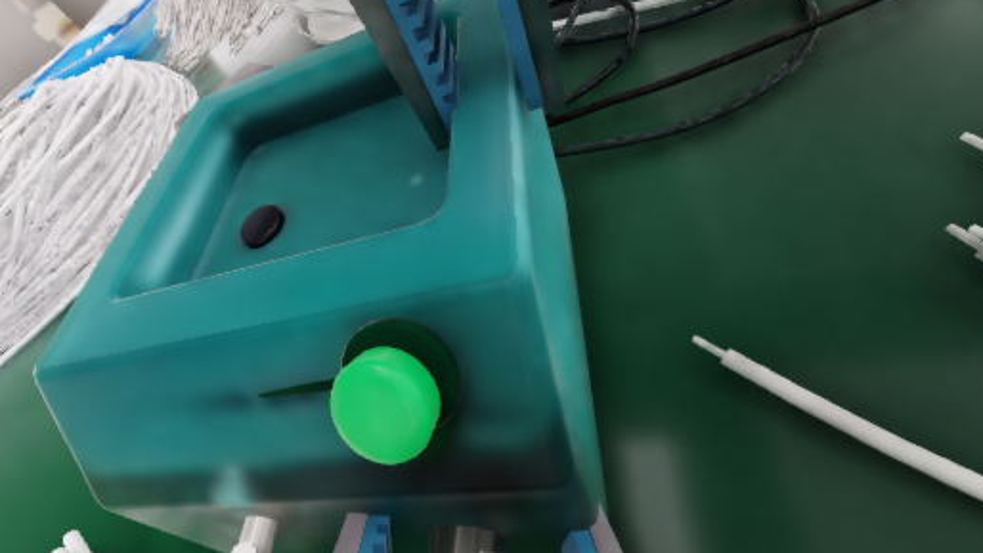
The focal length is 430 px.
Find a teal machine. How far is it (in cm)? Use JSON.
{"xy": [343, 372], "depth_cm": 5.6}
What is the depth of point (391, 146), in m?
0.104
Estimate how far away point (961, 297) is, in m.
0.090
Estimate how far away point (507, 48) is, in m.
0.085
